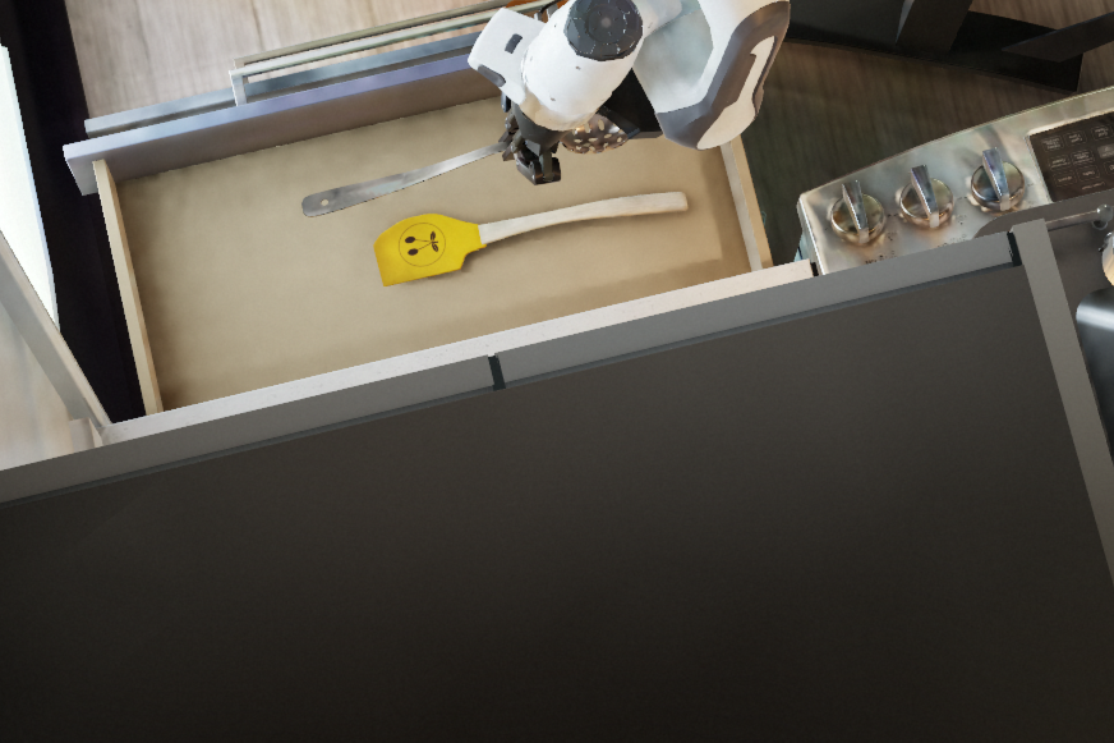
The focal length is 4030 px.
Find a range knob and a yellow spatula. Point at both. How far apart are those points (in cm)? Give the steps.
Range knob: at (995, 186), depth ≈ 386.0 cm
Yellow spatula: at (400, 243), depth ≈ 406.7 cm
Offset in the image plane ≈ 58.2 cm
Depth offset = 406.7 − 386.0 = 20.7 cm
Total distance = √(offset in the image plane² + depth offset²) = √(58.2² + 20.7²) = 61.8 cm
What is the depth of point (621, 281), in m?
4.062
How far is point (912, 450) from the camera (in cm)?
224.9
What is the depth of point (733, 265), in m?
4.067
